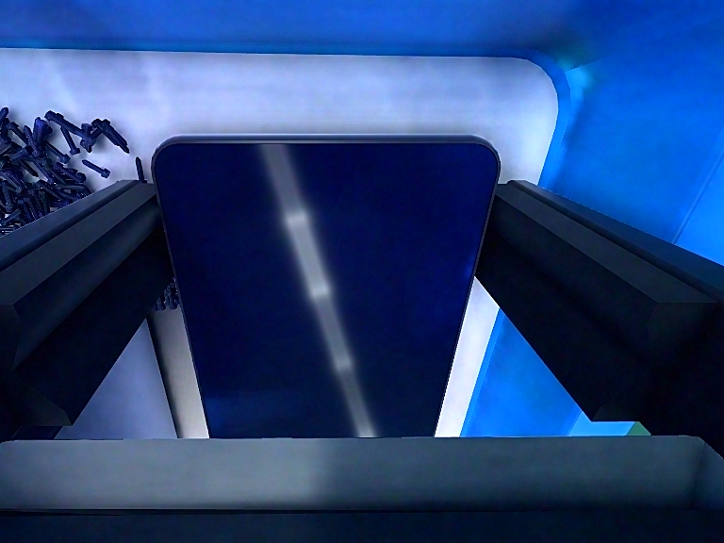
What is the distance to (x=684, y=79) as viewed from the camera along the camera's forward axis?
7.2 centimetres

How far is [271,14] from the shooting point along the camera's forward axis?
0.07 m

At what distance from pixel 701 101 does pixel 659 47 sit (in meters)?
0.01

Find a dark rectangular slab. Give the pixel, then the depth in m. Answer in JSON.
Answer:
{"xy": [301, 312], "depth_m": 0.095}

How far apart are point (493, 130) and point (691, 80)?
34 mm

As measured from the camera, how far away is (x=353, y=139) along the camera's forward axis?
0.07 metres

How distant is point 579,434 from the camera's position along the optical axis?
107 millimetres

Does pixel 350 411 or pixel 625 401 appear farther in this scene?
pixel 350 411

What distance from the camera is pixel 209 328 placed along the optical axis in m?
0.09

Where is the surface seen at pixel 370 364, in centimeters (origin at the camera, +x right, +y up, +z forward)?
(0.1, -2.7, 10.7)

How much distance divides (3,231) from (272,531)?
12.3cm

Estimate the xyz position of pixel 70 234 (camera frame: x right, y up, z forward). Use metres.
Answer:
(-0.050, 0.006, 0.055)

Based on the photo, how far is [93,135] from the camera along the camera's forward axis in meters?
0.08

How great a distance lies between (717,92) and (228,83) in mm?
93

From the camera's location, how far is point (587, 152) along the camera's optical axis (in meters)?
0.09

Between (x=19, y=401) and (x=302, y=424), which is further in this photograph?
(x=302, y=424)

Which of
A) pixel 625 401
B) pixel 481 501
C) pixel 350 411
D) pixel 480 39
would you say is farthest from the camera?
pixel 350 411

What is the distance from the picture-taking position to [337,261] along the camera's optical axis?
0.09 m
